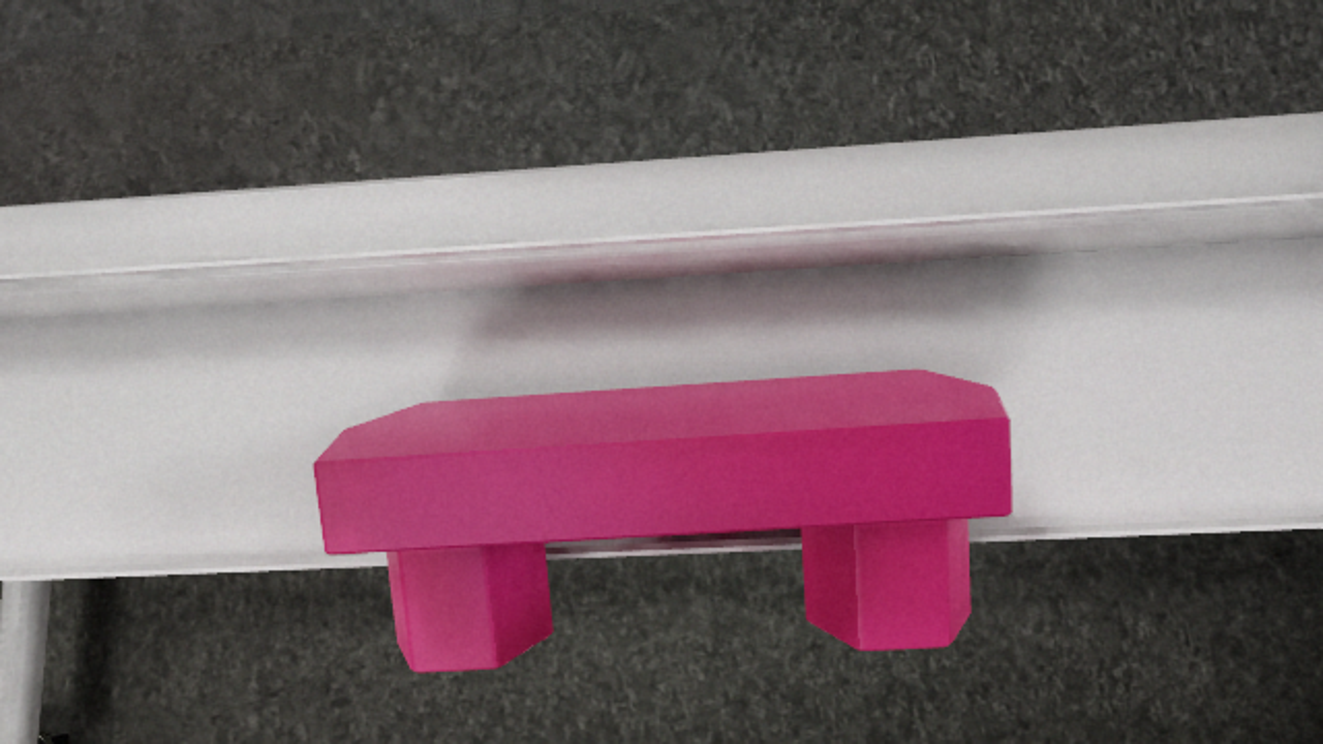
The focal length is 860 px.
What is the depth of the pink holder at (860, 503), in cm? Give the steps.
True size: about 12.9 cm
Opposite edges: (322, 537), (1012, 504)
Apparent size = sqrt((1012 - 322)^2 + (537 - 504)^2) = 691 px
Depth = focal length * true size / apparent size = 860 * 12.9 / 691 = 16.1 cm
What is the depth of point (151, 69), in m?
1.028
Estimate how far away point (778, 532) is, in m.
0.218
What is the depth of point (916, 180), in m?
0.212
